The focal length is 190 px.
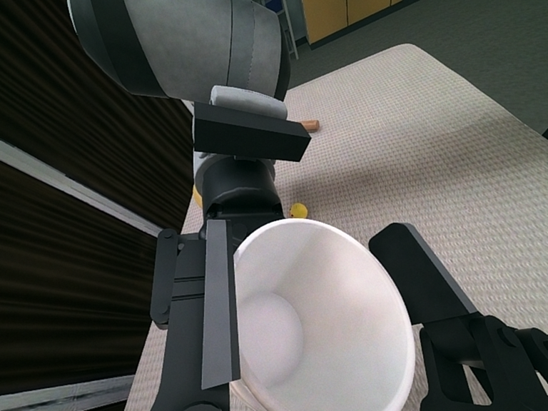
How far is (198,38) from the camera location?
0.15 meters

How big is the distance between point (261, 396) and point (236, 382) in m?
0.04

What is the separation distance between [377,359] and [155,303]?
11.0 cm

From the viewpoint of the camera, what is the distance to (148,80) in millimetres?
161

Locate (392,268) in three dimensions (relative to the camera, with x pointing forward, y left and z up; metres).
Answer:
(0.083, -0.053, -0.028)

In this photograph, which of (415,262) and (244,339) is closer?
(415,262)

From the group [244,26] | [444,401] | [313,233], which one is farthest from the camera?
[244,26]

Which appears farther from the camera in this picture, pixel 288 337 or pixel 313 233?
pixel 288 337

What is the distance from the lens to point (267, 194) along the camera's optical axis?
16.1cm

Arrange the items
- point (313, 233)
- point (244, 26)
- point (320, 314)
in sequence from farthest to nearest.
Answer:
point (244, 26) → point (320, 314) → point (313, 233)

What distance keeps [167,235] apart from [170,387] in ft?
0.36

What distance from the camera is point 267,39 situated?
16.7cm

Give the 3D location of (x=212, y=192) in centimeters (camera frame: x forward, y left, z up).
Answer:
(15.8, 5.2, 1.1)

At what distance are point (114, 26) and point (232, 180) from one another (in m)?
0.13

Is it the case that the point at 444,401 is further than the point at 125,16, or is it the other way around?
the point at 125,16

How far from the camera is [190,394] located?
0.03 m

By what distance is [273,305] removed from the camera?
0.14 meters

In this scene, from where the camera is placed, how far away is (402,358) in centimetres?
6.5

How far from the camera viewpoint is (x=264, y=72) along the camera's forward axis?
0.580 ft

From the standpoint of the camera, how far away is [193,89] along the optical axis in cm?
17.6

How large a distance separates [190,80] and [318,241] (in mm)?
178

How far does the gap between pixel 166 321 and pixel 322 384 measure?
0.09 metres

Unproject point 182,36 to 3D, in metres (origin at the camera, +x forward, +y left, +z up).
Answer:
(0.145, 0.071, 0.130)
